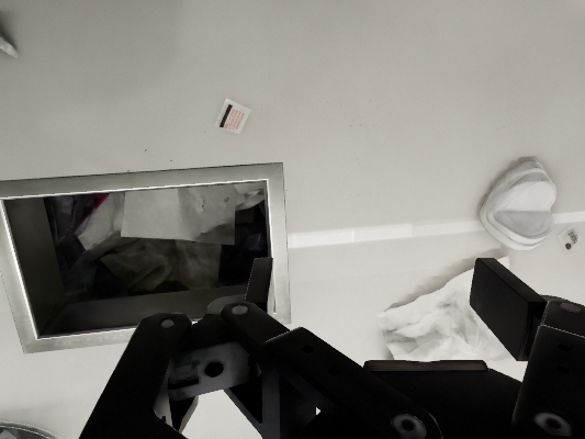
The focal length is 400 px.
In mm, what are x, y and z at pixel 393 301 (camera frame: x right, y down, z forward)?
(120, 97, 467)

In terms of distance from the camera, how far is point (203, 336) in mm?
110

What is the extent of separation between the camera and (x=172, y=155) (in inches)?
15.35

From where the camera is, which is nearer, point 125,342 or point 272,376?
point 272,376

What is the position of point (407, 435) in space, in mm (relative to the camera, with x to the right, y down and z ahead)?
(19, 36, 66)

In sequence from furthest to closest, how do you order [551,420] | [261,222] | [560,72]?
[261,222], [560,72], [551,420]

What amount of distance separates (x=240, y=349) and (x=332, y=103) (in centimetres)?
32.6

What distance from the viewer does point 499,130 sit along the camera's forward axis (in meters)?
0.422

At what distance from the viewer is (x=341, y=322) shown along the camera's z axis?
1.532 ft

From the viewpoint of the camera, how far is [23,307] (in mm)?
415

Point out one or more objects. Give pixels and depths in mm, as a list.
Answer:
- white folded lid (504,216): 436 mm

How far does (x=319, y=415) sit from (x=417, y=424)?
0.022m

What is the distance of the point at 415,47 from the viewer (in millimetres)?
387

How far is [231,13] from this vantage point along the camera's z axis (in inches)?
14.17

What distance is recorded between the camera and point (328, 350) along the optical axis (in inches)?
3.46

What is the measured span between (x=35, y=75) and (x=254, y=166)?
0.209 m

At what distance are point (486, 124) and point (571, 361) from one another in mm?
388

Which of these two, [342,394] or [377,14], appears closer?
[342,394]
